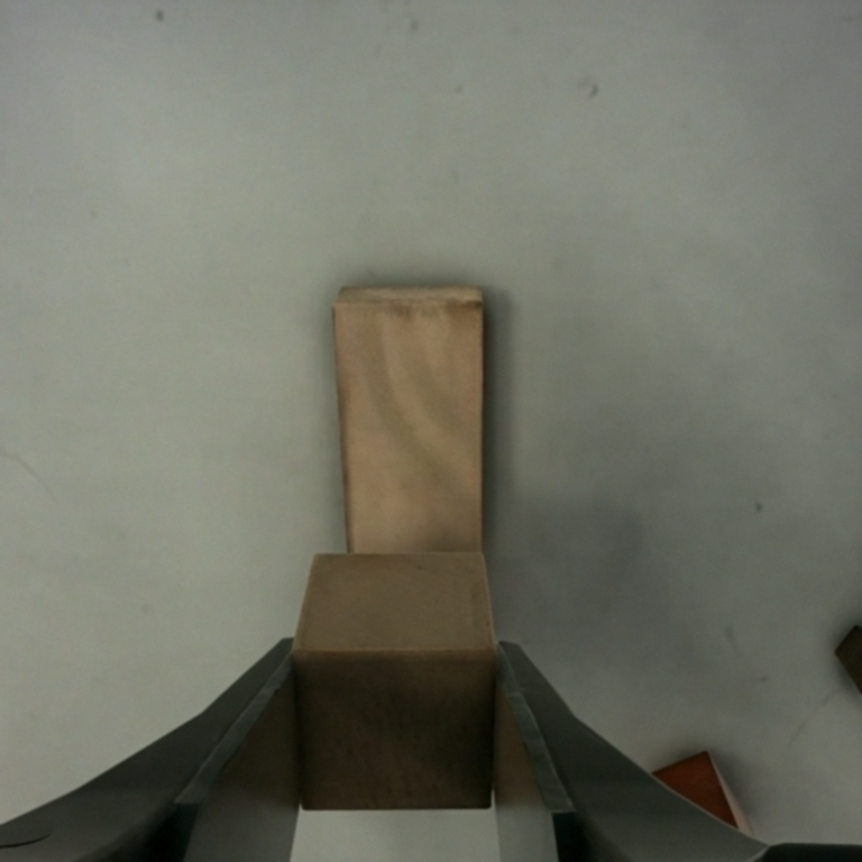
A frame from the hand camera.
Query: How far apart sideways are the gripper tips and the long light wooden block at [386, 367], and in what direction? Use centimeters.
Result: left: 0.4
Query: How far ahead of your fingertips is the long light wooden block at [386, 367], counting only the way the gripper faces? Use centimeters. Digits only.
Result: 5.6
